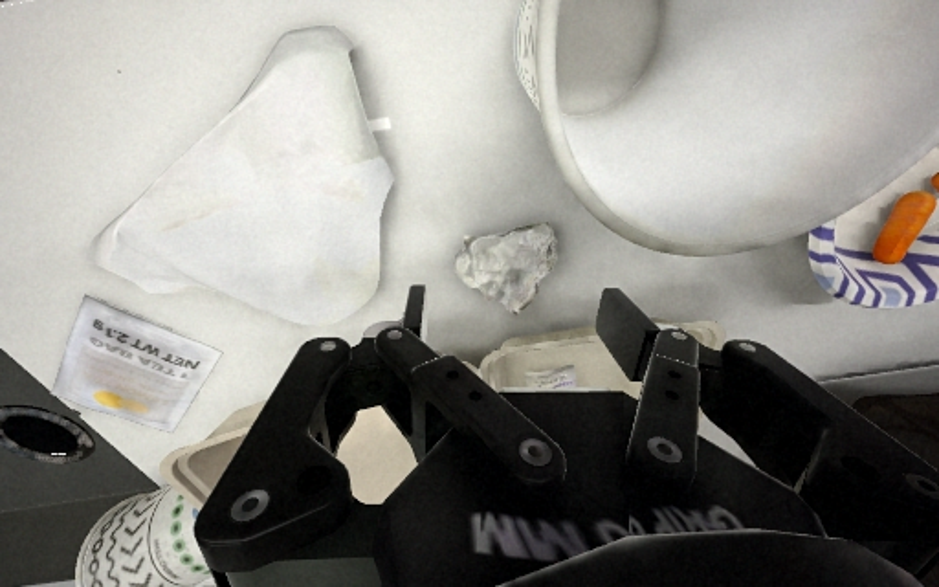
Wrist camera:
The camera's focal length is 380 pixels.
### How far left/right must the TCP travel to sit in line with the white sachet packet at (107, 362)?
Left 0.246 metres.

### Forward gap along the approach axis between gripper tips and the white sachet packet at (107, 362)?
About 0.059 metres.

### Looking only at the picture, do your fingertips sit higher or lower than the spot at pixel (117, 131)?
Lower.

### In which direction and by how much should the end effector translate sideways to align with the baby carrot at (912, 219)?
Right 0.215 metres.

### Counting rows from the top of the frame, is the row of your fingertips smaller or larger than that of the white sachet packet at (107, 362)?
Smaller.

